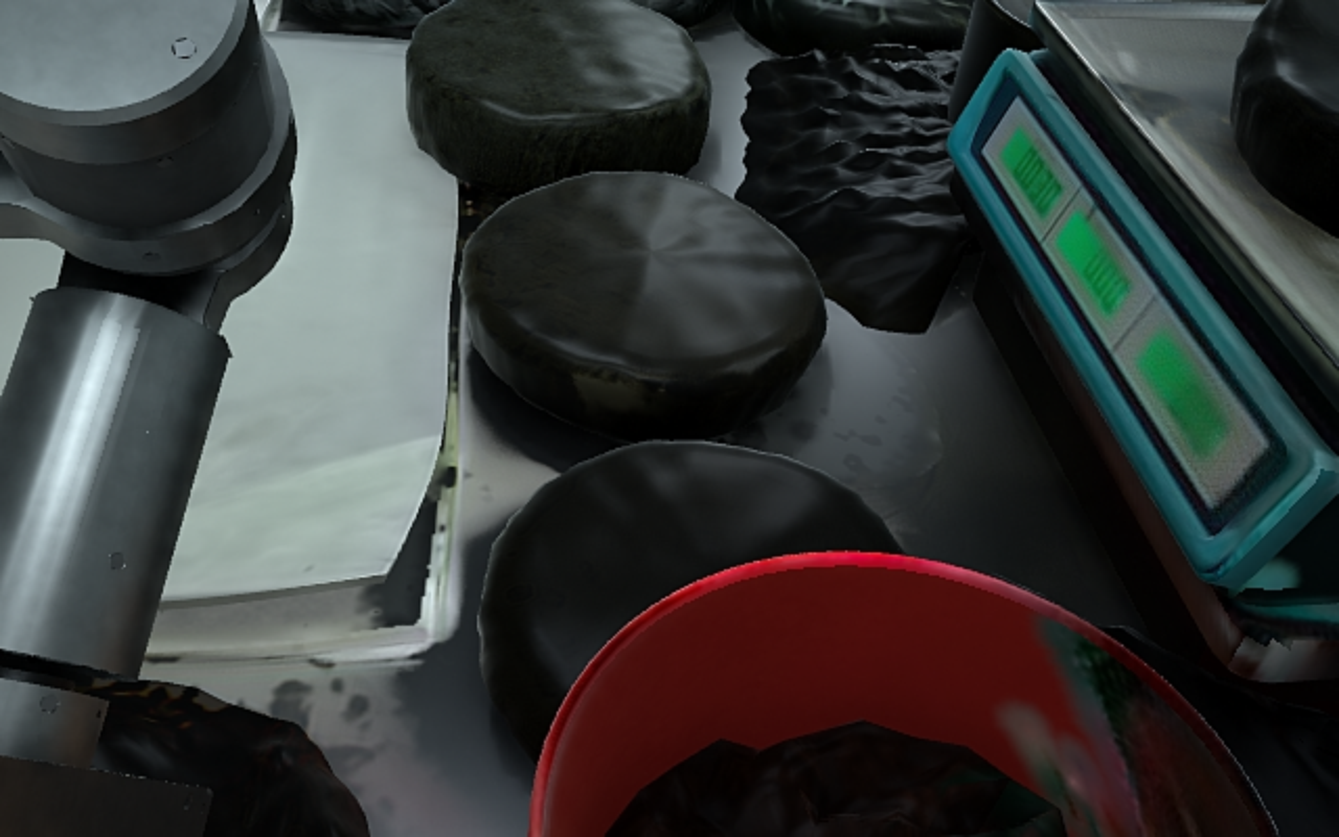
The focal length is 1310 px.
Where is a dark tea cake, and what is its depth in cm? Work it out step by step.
Pixel: (643, 283)
Endpoints: (464, 307), (826, 307)
Apparent size = 826 - 464 = 362 px
True size ≈ 18.2 cm
Depth = focal length * true size / apparent size = 1310 * 18.2 / 362 = 65.9 cm
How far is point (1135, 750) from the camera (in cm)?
32.3
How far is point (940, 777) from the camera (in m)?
0.355
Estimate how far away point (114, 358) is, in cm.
29.8
